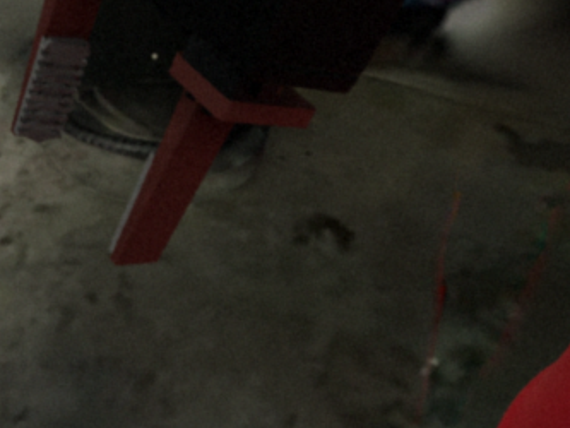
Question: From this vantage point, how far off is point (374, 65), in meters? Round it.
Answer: 1.6

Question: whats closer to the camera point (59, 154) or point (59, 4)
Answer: point (59, 4)

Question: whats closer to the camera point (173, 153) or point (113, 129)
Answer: point (173, 153)

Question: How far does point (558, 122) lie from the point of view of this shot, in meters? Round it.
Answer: 1.6

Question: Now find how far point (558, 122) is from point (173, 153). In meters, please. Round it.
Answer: 1.5

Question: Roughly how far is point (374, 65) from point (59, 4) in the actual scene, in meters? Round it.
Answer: 1.4

